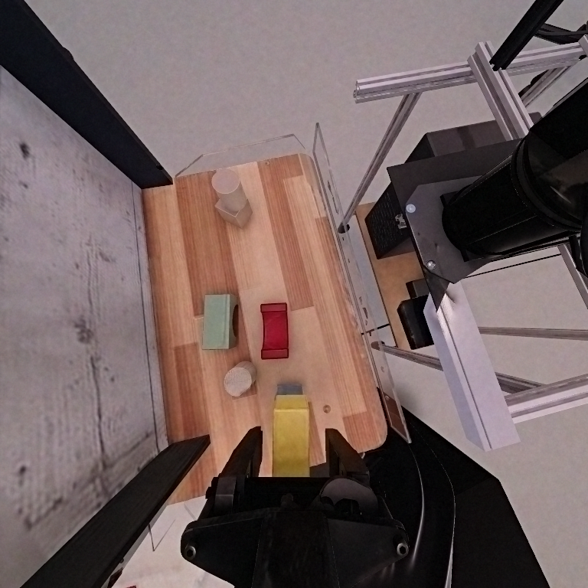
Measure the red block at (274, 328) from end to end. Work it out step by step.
Physical size ≈ 5.9 cm
Edge pixels: (274, 303), (275, 358)
Apparent size = √((275 - 274)² + (358 - 303)²) = 55 px
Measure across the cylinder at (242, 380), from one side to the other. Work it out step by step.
Physical size ≈ 2.7 cm
Edge pixels: (231, 369), (250, 387)
Apparent size = √((250 - 231)² + (387 - 369)²) = 26 px
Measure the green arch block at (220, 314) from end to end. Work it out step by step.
Physical size ≈ 5.9 cm
Edge pixels: (219, 349), (221, 294)
Apparent size = √((221 - 219)² + (349 - 294)²) = 55 px
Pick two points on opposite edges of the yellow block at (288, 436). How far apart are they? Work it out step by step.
Physical size ≈ 2.8 cm
Edge pixels: (272, 436), (309, 436)
Apparent size = 309 - 272 = 37 px
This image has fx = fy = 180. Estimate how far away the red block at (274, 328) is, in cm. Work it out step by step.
Distance = focal length · physical size / apparent size = 180 · 5.9 / 55 = 19.3 cm
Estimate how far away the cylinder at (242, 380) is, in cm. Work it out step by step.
Distance = focal length · physical size / apparent size = 180 · 2.7 / 26 = 18.7 cm
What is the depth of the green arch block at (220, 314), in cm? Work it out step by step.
Distance = focal length · physical size / apparent size = 180 · 5.9 / 55 = 19.3 cm
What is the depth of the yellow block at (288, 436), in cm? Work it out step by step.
Distance = focal length · physical size / apparent size = 180 · 2.8 / 37 = 13.6 cm
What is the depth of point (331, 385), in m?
0.209
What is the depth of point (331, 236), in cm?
23.9
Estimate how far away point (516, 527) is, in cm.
23.3
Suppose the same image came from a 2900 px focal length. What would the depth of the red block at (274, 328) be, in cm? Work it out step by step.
Distance = focal length · physical size / apparent size = 2900 · 5.9 / 55 = 311.1 cm
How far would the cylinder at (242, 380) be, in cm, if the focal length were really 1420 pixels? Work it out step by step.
Distance = focal length · physical size / apparent size = 1420 · 2.7 / 26 = 147.5 cm
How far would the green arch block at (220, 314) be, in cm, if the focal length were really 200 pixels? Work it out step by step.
Distance = focal length · physical size / apparent size = 200 · 5.9 / 55 = 21.5 cm
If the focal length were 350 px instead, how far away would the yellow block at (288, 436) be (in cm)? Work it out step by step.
Distance = focal length · physical size / apparent size = 350 · 2.8 / 37 = 26.5 cm
